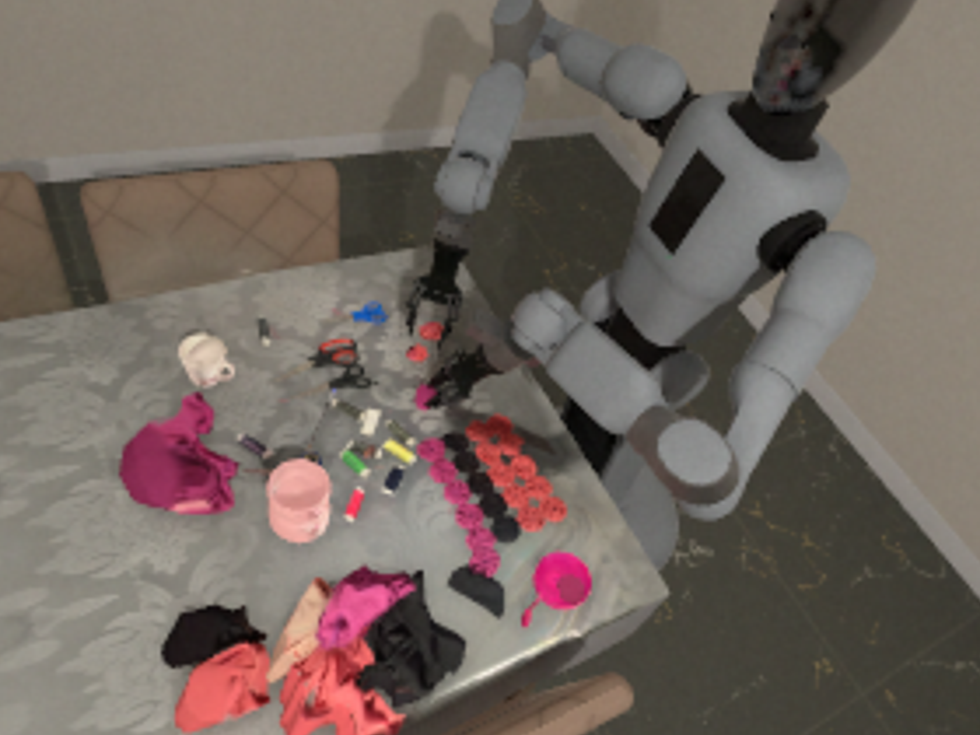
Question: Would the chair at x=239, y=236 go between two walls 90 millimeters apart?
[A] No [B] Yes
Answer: [A] No

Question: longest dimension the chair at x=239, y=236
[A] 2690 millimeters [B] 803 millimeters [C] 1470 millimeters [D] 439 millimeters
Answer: [D] 439 millimeters

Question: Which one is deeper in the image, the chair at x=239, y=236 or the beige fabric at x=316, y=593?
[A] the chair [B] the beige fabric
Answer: [A] the chair

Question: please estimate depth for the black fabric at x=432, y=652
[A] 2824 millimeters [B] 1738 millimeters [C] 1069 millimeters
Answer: [C] 1069 millimeters

